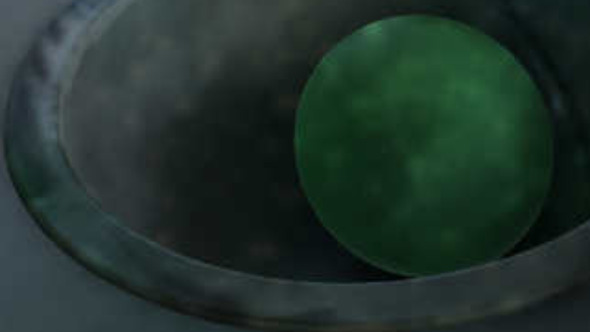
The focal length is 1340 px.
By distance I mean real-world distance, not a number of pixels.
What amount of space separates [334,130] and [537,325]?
0.09 meters

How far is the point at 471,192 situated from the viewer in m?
0.30

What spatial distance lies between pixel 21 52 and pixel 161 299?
0.10 meters

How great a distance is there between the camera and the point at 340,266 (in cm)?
34.9

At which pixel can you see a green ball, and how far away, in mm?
(450,137), 301 mm

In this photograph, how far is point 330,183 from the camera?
12.38 inches

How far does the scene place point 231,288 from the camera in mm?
254

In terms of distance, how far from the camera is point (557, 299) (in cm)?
24.6

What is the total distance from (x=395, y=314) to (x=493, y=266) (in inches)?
0.86

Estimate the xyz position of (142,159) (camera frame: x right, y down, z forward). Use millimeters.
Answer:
(-39, -2, 345)

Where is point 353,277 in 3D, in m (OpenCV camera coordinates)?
(0.015, 0.029, 0.345)

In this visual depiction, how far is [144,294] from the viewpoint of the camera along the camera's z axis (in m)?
0.26

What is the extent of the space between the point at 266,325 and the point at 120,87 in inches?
4.54

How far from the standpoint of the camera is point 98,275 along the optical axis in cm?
26.3

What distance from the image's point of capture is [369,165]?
305mm
